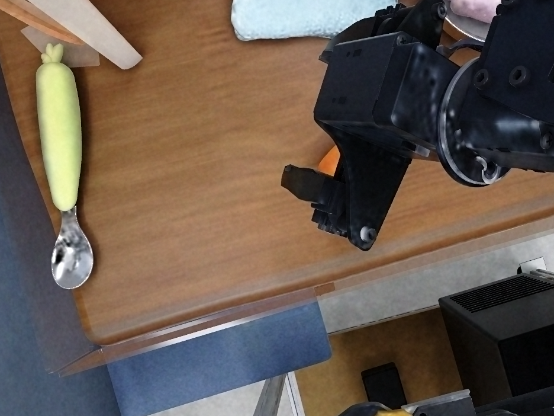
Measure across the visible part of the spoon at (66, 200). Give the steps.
Actual span ≈ 14.9 cm
Opposite edges: (53, 47), (74, 288)
Span in the image = √((74 − 53)² + (288 − 47)²) = 242 px
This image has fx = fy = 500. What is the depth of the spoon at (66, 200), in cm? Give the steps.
Depth = focal length × actual span / span in the image = 500 × 14.9 / 242 = 30.8 cm
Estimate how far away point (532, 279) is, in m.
0.792
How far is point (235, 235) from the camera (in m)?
0.326
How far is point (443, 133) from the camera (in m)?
0.146
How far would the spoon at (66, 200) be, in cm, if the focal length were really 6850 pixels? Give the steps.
Depth = focal length × actual span / span in the image = 6850 × 14.9 / 242 = 421.8 cm
